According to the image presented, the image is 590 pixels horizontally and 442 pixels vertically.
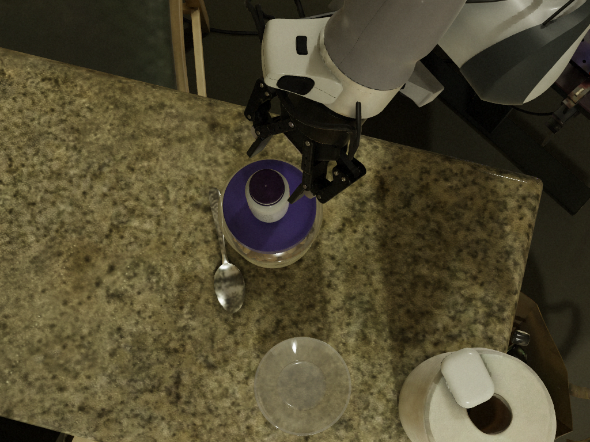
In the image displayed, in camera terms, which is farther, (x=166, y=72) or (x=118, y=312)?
(x=166, y=72)

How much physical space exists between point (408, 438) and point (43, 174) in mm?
611

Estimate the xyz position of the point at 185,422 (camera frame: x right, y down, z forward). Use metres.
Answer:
(-0.145, 0.267, 1.345)

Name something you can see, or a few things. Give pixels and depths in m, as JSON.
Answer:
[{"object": "small white case", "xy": [465, 385], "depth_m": 1.059}, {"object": "clear plastic cup", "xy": [291, 378], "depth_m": 1.353}, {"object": "silver utensil", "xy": [227, 277], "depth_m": 1.373}]

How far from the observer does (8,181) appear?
4.584 ft

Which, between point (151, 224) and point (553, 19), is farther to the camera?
point (151, 224)

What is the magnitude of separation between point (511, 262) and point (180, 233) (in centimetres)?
45.3

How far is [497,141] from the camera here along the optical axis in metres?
2.31

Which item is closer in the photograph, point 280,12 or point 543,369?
point 543,369

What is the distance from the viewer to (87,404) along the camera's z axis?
4.426 ft

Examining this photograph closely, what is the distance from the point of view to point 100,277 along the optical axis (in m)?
1.38

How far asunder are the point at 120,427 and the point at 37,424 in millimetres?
111

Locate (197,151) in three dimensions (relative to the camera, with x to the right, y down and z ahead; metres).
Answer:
(-0.135, -0.097, 1.404)

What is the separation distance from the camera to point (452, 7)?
811mm

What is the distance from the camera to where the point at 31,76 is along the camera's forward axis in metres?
1.42

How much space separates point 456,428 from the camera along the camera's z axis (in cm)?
107.0

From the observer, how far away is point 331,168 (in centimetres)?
140.0

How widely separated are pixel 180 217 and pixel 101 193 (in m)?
0.12
